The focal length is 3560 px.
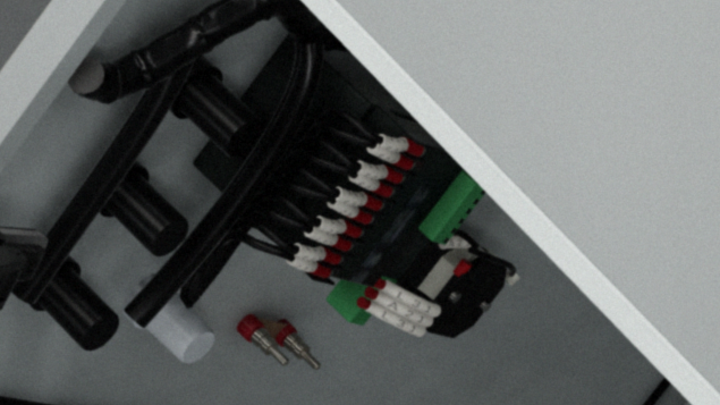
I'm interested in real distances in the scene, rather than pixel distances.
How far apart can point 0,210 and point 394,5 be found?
247 mm

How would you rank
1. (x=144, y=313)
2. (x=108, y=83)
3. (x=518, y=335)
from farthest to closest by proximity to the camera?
(x=518, y=335), (x=144, y=313), (x=108, y=83)

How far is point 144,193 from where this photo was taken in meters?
1.596

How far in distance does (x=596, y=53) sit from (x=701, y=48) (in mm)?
43

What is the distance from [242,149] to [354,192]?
56 millimetres

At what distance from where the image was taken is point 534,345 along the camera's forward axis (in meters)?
2.038

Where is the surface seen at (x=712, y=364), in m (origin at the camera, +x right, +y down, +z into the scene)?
(0.131, 0.060, 1.329)

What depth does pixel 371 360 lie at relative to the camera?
6.272 ft

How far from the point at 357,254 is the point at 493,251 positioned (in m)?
0.294

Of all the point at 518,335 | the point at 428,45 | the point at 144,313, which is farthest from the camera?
the point at 518,335

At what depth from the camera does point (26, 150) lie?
1.557 meters

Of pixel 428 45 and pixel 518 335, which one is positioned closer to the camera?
pixel 428 45

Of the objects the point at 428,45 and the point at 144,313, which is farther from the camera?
the point at 144,313

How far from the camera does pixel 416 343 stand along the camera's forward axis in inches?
76.19

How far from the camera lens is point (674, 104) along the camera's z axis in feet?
4.437

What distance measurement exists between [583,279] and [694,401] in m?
0.067

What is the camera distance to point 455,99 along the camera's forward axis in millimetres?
1398

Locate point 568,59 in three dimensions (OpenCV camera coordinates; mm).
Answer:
(80, -55, 1377)

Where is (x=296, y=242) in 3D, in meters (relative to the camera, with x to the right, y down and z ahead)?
(-0.029, 0.018, 1.630)

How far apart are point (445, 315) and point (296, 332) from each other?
8.3 cm

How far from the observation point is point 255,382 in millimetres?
1839

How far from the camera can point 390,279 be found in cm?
167.8
